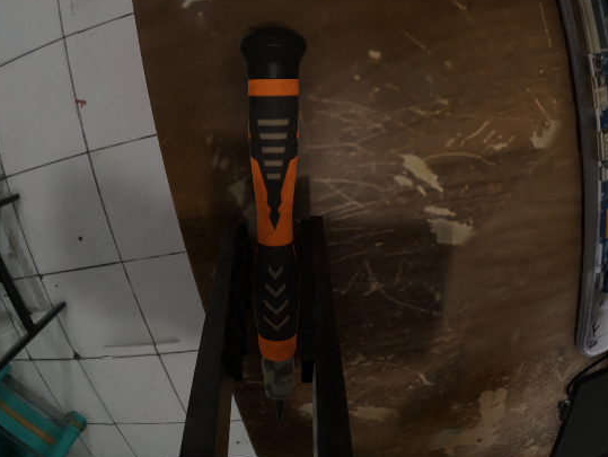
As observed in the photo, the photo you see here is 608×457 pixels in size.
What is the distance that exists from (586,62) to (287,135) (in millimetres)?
133

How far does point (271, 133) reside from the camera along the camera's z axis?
11.2 cm

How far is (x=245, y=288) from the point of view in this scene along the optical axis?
0.392ft

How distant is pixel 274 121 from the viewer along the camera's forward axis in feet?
0.363

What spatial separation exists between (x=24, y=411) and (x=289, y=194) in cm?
147.0

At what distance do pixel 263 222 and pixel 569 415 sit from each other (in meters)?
0.246

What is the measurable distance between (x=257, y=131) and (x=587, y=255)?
172mm

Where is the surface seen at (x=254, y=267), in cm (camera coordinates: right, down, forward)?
(-1.6, 1.3, 13.2)

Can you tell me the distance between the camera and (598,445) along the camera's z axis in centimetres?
22.9

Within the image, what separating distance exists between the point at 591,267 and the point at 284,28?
18.1 centimetres

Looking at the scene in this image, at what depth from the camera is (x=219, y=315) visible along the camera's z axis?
0.336 feet

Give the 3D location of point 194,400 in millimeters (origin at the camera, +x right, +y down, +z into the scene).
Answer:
(-25, 41, 86)

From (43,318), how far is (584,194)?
119.9cm

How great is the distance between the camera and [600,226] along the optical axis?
0.156 meters

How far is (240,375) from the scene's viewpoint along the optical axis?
106 mm

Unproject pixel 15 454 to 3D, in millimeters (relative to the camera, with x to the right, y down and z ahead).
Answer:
(-1119, 915, 1119)

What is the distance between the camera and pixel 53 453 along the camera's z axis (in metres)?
0.995

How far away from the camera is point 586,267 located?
0.564 ft
